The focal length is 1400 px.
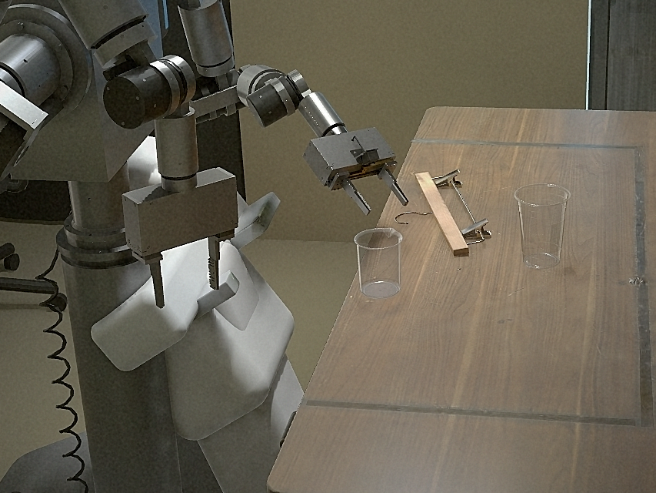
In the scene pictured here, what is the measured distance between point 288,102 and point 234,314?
390mm

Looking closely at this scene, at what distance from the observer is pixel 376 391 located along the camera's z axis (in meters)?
2.021

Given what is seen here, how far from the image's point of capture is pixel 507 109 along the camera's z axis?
3068mm

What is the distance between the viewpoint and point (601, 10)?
413.9cm

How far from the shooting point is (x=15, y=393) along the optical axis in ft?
12.442

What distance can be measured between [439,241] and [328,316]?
165.5cm

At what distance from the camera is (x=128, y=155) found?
2232 millimetres

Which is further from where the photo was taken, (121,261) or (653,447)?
(121,261)

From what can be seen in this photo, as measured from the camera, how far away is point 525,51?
4171mm

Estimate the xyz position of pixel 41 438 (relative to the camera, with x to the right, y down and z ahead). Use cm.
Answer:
(-73.3, 49.0, 357.8)

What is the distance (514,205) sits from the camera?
102.28 inches

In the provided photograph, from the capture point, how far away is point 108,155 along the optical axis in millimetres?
2144

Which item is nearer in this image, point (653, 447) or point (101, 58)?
point (101, 58)

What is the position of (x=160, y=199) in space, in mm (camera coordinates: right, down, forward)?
(-212, -59, 1772)

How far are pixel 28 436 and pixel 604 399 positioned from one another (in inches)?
79.17

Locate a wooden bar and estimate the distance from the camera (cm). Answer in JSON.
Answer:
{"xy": [442, 219], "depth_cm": 252.6}

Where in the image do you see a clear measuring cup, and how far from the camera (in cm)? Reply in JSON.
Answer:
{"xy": [377, 251], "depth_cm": 223.9}

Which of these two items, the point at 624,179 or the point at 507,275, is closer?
the point at 507,275

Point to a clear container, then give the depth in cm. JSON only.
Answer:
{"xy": [549, 200], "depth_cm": 236.9}

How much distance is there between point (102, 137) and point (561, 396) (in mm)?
781
